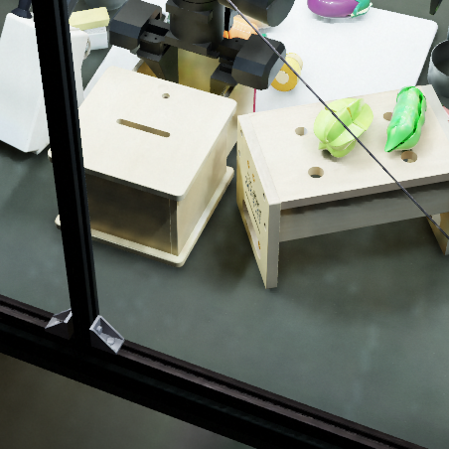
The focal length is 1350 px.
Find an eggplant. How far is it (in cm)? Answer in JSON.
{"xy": [317, 0], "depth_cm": 164.2}
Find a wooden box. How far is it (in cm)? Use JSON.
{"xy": [144, 174], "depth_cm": 134.5}
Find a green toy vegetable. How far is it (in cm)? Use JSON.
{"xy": [405, 97], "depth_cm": 134.7}
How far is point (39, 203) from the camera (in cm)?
147.2
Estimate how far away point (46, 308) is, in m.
1.37
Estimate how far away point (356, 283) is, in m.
1.39
